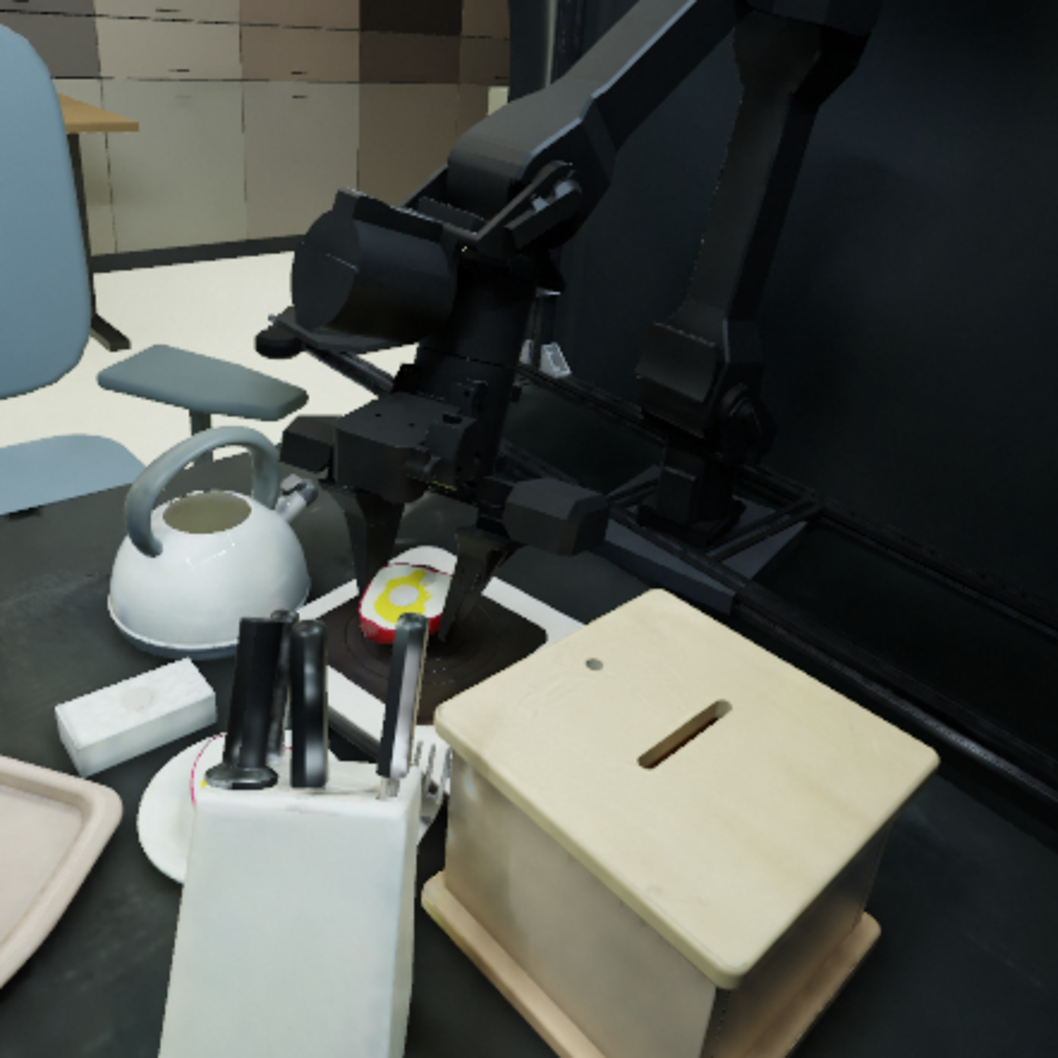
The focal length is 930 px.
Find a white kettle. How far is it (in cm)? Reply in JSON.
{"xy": [214, 558], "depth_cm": 55.5}
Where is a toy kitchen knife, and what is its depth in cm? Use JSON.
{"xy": [309, 767], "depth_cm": 30.9}
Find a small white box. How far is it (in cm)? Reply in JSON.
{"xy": [106, 743], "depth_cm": 47.3}
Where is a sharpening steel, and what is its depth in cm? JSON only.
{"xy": [242, 714], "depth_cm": 31.1}
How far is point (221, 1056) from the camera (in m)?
0.287
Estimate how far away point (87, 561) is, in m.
0.647
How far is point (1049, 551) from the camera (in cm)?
66.7
